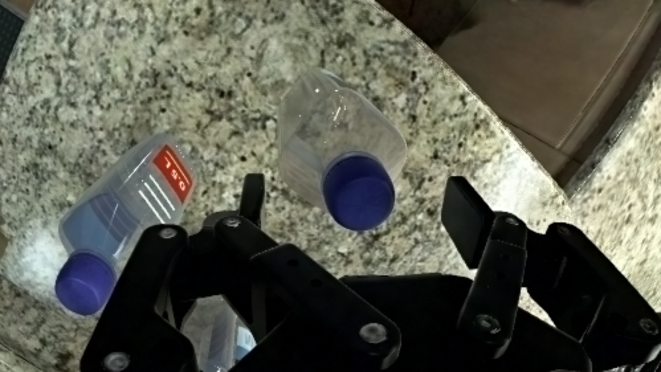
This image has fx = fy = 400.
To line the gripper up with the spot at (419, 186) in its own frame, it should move 4 inches right and 3 inches down.
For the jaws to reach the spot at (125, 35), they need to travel 6 inches left, 2 inches up and 7 inches forward.
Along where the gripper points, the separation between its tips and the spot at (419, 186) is 7 inches.
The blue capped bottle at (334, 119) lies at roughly 8 inches from the camera.
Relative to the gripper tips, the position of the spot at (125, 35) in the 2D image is higher.
